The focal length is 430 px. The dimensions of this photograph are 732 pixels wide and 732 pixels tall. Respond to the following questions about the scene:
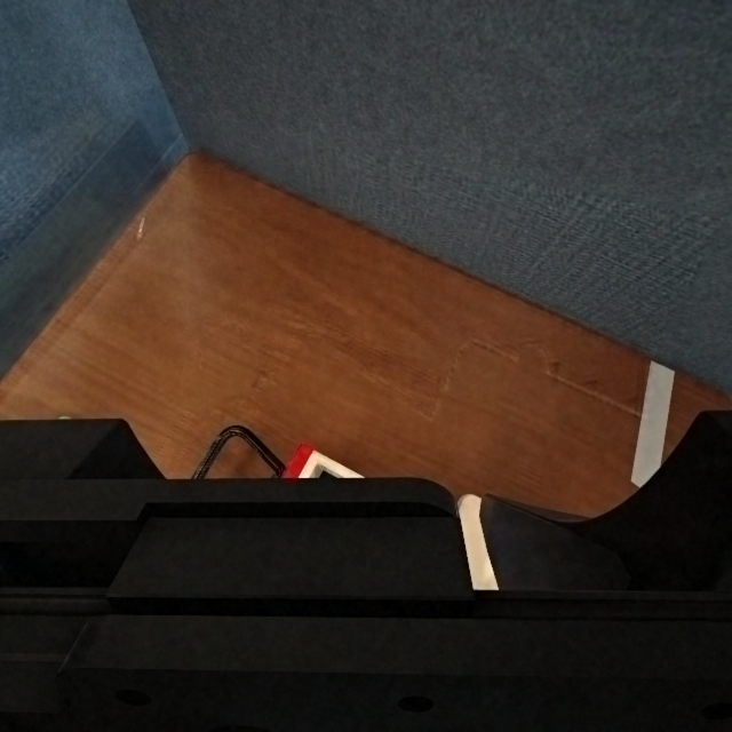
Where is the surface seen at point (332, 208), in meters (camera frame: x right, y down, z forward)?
(-0.035, -0.162, 0.446)

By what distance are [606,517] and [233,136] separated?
1.495 ft

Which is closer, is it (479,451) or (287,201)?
(479,451)

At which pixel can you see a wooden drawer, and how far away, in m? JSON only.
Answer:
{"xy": [310, 459], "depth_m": 0.275}

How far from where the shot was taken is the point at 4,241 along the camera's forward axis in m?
0.388

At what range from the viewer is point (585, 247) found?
0.339 m

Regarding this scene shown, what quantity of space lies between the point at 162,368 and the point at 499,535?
330 mm

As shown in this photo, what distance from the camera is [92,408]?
0.362 m

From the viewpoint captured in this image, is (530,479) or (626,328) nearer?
(530,479)

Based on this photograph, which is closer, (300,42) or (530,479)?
(300,42)

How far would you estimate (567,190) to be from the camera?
301 millimetres

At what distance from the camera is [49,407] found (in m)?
0.360

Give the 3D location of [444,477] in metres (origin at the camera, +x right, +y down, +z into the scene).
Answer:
(0.065, 0.093, 0.361)

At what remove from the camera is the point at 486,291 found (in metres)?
0.418

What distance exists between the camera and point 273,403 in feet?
1.222

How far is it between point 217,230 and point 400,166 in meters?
0.188

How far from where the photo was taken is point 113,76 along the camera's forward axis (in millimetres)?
425

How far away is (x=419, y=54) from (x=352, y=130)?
89 millimetres
